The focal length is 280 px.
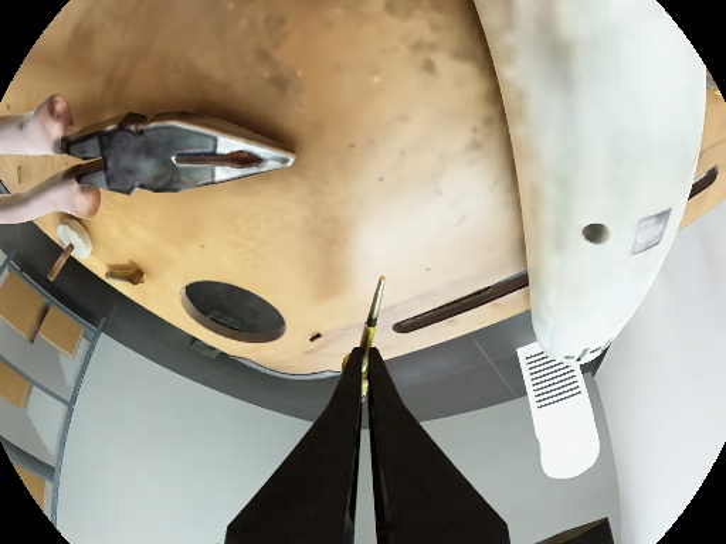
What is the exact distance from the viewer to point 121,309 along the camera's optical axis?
1.183m

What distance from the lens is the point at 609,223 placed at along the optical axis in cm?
5.3

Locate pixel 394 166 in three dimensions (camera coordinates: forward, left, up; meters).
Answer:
(0.099, -0.012, 0.040)

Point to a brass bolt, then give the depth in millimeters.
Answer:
[139,278], 140 millimeters

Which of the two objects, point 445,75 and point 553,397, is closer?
point 445,75

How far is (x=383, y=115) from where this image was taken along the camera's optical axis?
3.28 inches

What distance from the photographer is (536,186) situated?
0.230ft

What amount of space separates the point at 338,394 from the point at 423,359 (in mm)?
1514

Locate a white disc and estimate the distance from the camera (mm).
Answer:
(71, 241), 107 mm

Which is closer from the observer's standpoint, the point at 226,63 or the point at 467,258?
the point at 226,63

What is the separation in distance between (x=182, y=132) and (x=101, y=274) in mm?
177

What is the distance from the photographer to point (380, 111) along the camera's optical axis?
0.270 ft

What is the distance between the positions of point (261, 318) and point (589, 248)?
1.225 meters

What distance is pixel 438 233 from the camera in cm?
12.3

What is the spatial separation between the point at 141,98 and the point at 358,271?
0.132 meters

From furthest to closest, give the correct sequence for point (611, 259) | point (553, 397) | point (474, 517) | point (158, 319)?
point (158, 319) → point (553, 397) → point (611, 259) → point (474, 517)

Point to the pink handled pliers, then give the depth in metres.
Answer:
[189,149], 0.070 metres

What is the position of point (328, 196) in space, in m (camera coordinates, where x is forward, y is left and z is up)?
(0.109, 0.014, 0.031)

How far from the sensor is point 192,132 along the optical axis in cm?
6.6

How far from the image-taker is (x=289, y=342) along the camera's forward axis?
0.207 metres
